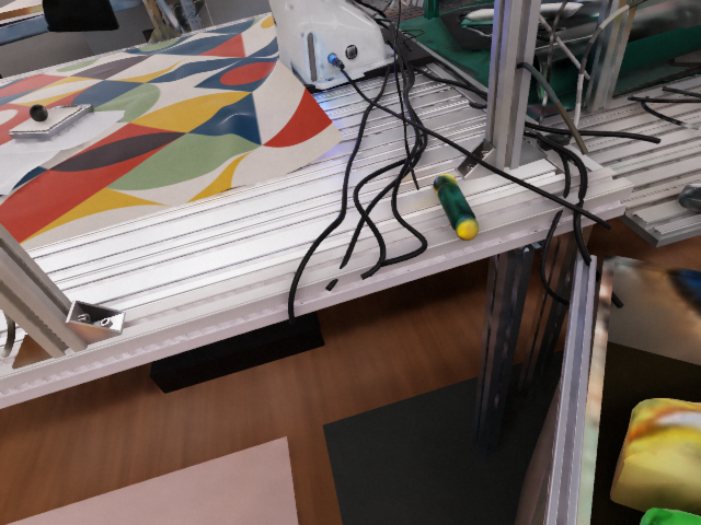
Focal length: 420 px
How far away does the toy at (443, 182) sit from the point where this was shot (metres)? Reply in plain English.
It's roughly 0.441 m from the lens.

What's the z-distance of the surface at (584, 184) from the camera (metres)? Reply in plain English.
0.425 m or so.

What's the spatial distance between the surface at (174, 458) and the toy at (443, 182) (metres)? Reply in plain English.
1.023 m

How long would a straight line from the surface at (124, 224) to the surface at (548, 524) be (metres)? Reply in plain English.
My estimate is 0.533 m.

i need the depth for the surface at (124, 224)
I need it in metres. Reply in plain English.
About 0.525 m.

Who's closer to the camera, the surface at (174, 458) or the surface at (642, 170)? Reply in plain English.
The nearer one is the surface at (642, 170).

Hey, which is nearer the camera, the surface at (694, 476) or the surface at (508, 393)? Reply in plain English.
Going with the surface at (694, 476).

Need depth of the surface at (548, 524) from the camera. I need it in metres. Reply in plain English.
Its depth is about 0.270 m.

